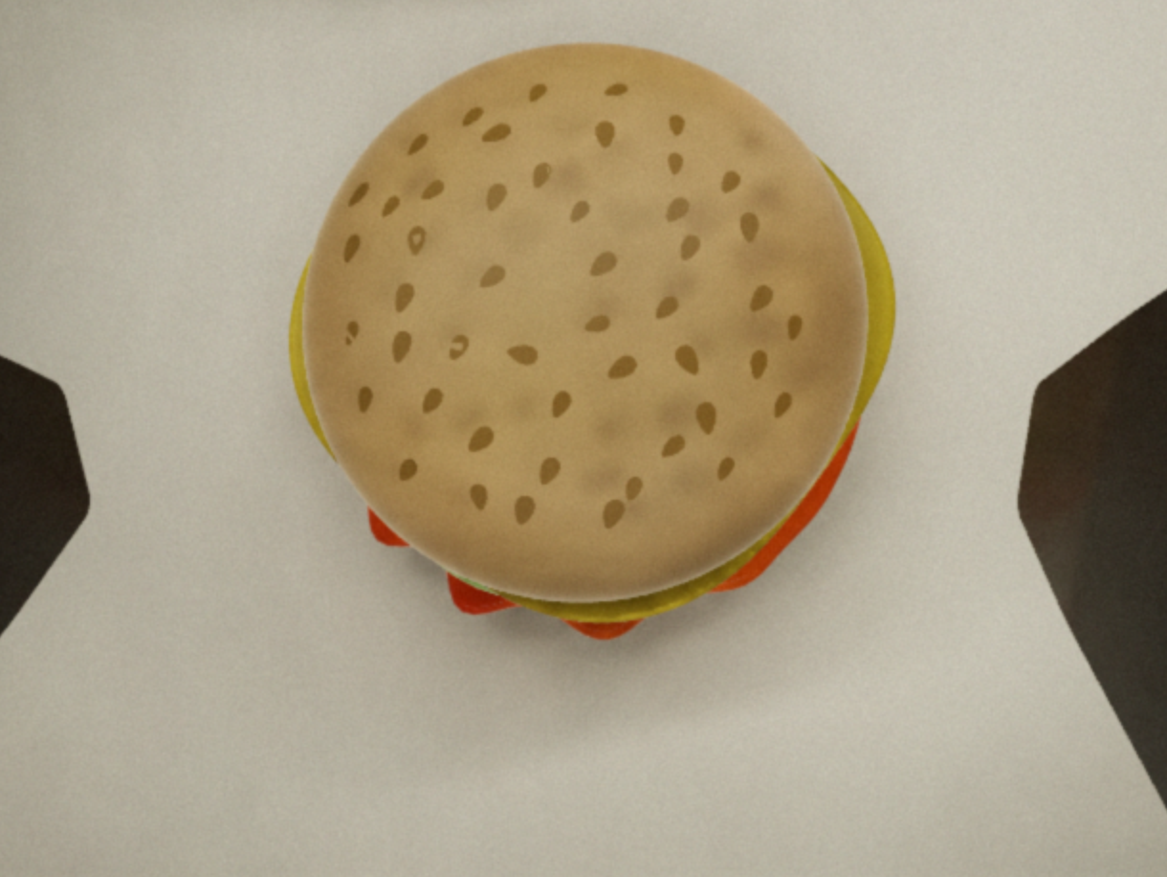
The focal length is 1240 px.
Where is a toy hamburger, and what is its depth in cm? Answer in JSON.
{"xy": [689, 332], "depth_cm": 12.8}
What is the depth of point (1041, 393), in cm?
9.3
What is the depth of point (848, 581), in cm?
18.6
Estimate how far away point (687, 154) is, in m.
0.133
